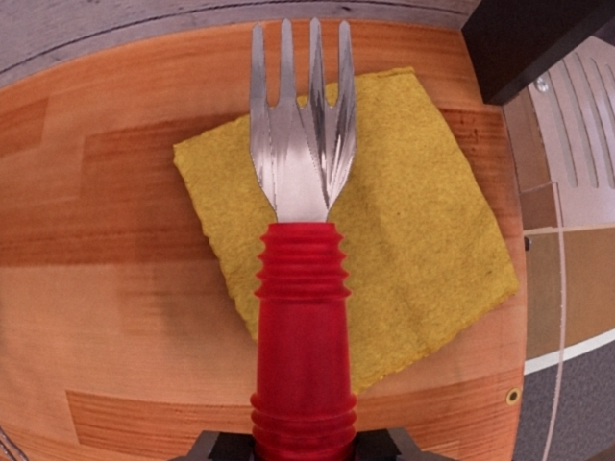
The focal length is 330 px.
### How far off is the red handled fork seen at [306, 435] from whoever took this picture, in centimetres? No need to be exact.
6 centimetres.

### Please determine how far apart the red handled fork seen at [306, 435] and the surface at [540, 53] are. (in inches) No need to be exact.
6 inches.

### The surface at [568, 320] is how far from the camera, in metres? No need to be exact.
0.21 metres.

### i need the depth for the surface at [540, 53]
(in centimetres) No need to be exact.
9 centimetres.

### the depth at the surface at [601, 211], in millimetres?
113 millimetres.

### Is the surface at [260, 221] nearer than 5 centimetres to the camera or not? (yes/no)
No.

